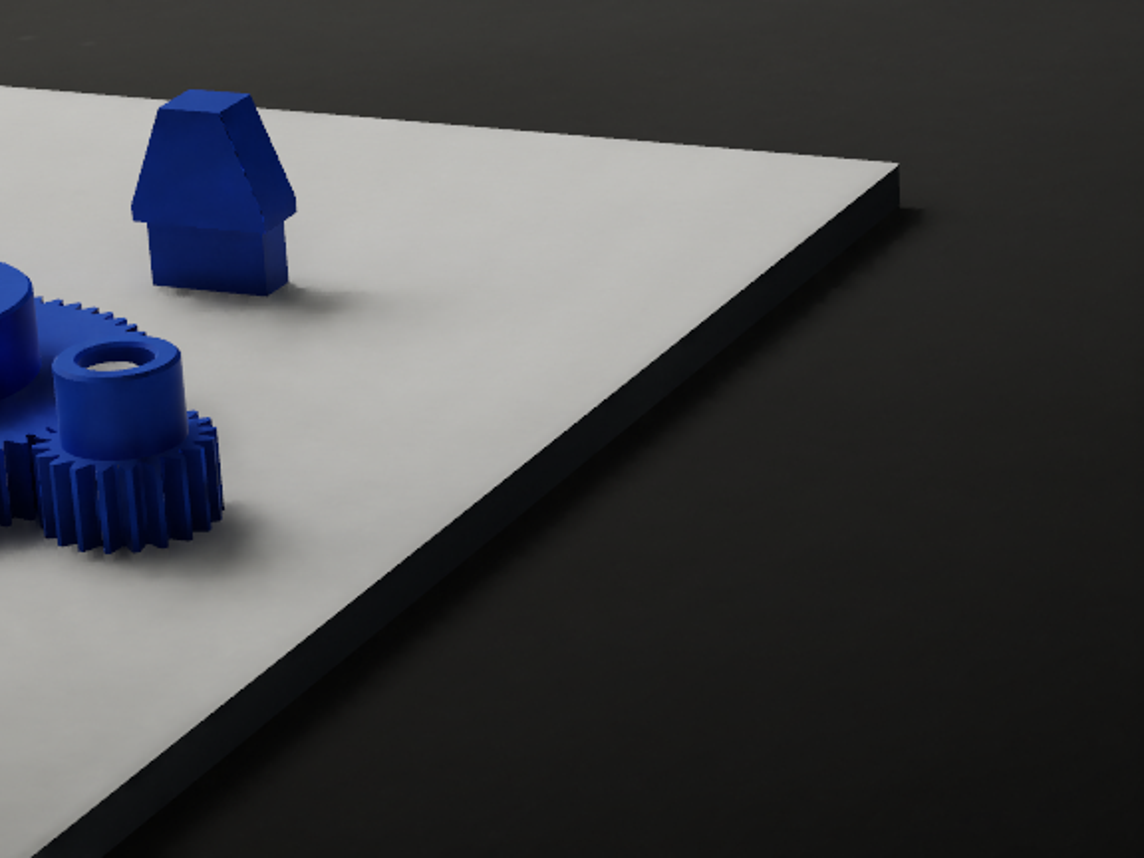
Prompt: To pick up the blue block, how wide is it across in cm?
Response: 2.2 centimeters.

